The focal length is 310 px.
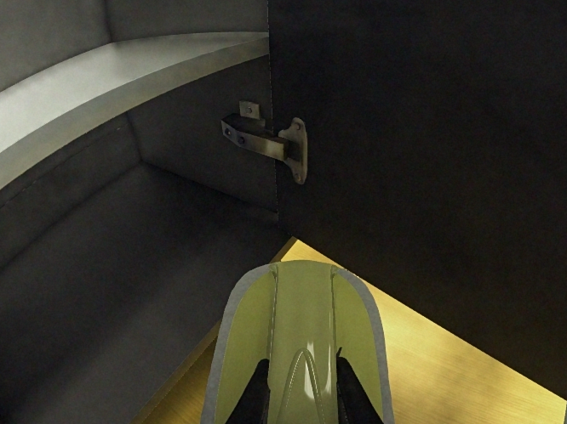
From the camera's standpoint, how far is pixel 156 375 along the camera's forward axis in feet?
0.689

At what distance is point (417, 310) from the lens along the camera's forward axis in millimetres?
240

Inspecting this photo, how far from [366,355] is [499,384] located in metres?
0.339

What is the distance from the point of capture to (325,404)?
2.83 inches

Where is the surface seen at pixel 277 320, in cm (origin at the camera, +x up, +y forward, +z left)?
(-3.4, 9.1, 0.2)

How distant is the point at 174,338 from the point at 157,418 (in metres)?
0.154

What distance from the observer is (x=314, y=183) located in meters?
0.256

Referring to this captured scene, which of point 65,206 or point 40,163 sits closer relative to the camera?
point 40,163

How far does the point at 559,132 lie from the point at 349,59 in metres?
0.128

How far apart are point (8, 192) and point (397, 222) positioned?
444mm

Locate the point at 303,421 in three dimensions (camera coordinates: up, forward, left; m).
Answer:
(-0.056, 0.069, -0.005)

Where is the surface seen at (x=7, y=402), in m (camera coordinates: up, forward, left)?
(-0.175, 0.167, 0.263)

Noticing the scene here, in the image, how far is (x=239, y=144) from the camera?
10.87 inches

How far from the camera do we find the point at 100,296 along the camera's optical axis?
269 millimetres

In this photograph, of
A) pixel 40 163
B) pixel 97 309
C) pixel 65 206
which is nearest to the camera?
pixel 97 309

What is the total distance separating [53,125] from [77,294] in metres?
0.238

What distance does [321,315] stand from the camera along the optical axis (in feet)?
0.304

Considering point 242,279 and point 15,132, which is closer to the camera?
point 15,132

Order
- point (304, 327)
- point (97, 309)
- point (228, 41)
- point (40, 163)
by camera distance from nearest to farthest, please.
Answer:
point (304, 327) → point (228, 41) → point (97, 309) → point (40, 163)

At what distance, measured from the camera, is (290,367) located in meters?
0.079

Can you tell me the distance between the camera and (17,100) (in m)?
0.160

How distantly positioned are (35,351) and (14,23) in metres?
0.363

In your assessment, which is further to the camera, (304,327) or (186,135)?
(186,135)
